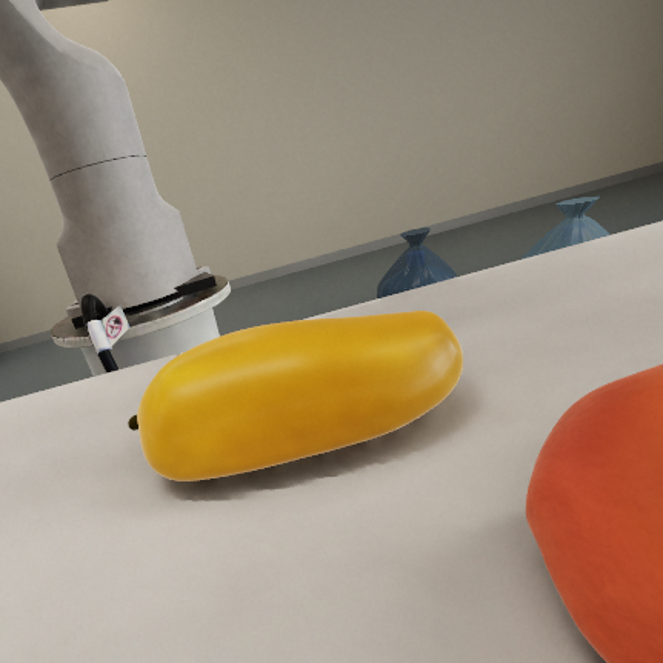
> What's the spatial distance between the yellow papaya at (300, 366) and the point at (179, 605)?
3.1 inches
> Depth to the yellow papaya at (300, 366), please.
5.3 inches
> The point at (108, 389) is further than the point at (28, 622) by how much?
5.8 inches
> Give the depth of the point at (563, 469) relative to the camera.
3.3 inches
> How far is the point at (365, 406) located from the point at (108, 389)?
7.0 inches
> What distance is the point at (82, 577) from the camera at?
3.8 inches
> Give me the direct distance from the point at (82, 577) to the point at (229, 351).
3.4 inches
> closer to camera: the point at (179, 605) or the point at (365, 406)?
the point at (179, 605)
